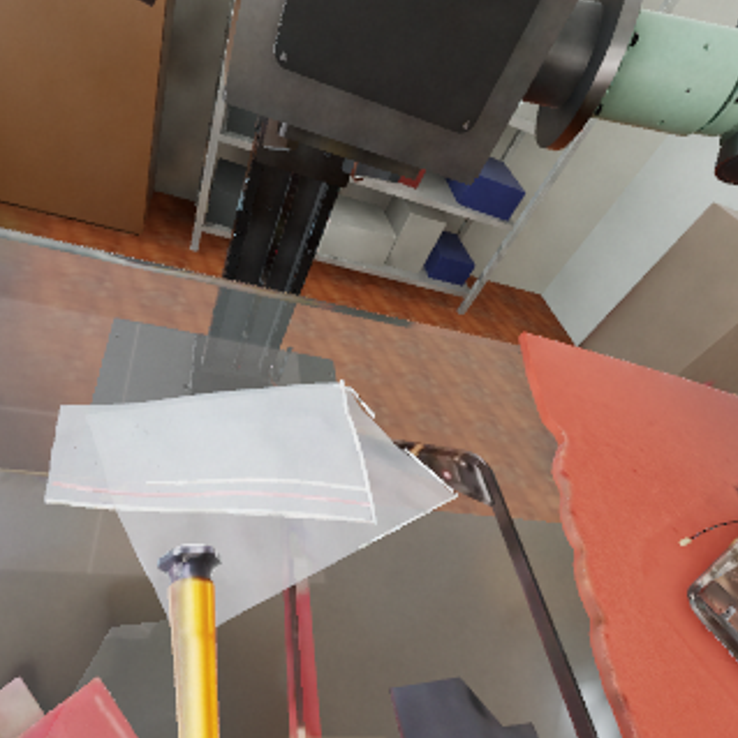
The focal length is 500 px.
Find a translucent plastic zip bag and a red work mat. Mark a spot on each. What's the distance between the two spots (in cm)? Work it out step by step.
Translucent plastic zip bag: pixel (248, 496), depth ≈ 12.1 cm
Red work mat: pixel (720, 466), depth ≈ 22.0 cm
Gap in the image plane ≈ 19.7 cm
Depth gap = 22.0 - 12.1 = 9.9 cm
Distance = sqrt(gap in the image plane^2 + depth gap^2) = sqrt(19.7^2 + 9.9^2) = 22.0 cm
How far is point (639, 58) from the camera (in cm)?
47.2
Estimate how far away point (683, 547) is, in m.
0.17
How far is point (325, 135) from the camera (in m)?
0.48
